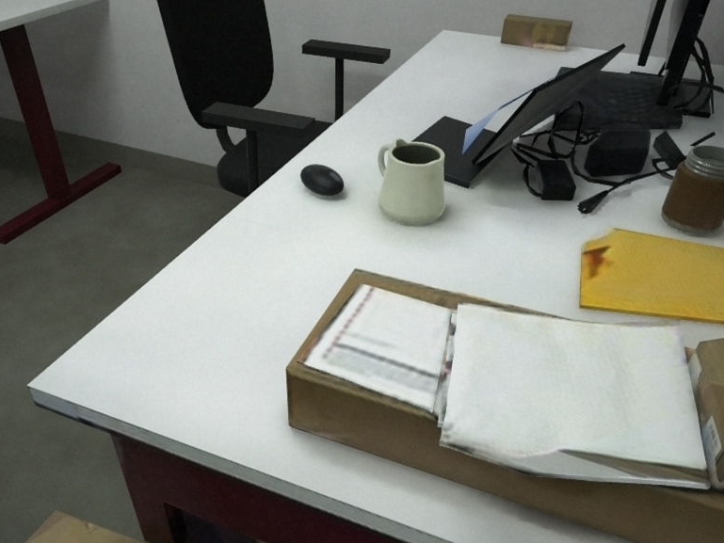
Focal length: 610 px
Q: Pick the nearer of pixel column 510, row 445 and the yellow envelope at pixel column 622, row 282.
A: Pixel column 510, row 445.
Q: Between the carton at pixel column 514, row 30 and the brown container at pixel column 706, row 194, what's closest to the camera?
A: The brown container.
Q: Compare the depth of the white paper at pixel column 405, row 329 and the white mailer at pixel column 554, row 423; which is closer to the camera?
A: The white mailer.
